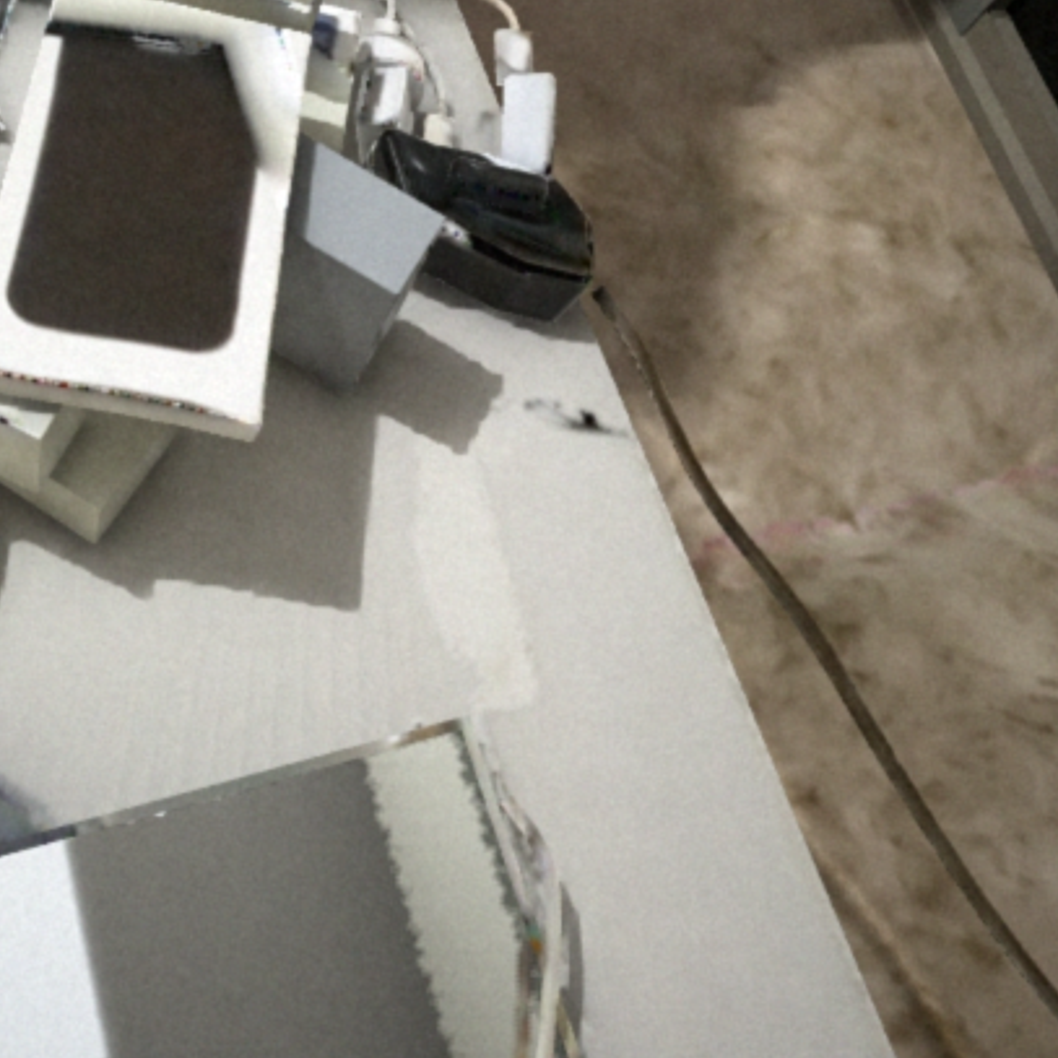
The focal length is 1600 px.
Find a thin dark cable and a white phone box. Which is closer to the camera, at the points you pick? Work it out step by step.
Thin dark cable: at (970, 887), depth ~ 57.3 cm
White phone box: at (97, 292), depth ~ 48.9 cm
Comparison: 48.9 < 57.3
Answer: white phone box
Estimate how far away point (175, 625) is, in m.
0.550
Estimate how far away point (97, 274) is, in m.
0.491
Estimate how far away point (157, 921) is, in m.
0.491
